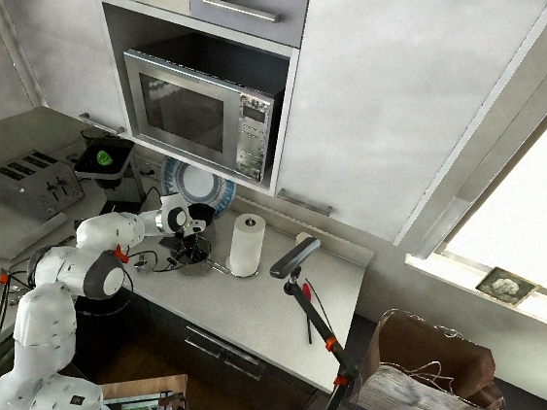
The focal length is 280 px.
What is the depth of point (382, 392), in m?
1.179
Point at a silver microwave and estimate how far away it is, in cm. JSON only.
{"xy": [174, 83], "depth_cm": 82.4}
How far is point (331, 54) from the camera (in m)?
0.617
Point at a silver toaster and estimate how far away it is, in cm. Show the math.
Position in the image: (29, 187)
Edges: (20, 211), (47, 155)
Apparent size = √((47 − 20)² + (211 − 155)²) = 62 px
Physical size ≈ 29.4 cm
Distance = focal length × physical size ÷ apparent size = 280 × 29.4 ÷ 62 = 132.8 cm
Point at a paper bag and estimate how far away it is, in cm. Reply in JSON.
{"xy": [420, 358], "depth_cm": 132.6}
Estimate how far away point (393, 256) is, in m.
1.366
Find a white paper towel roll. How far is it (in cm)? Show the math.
Position in the image: (249, 254)
Edges: (232, 241), (261, 248)
Apparent size = √((261 − 232)² + (248 − 241)²) = 30 px
Physical size ≈ 12.2 cm
Distance = focal length × physical size ÷ apparent size = 280 × 12.2 ÷ 30 = 113.9 cm
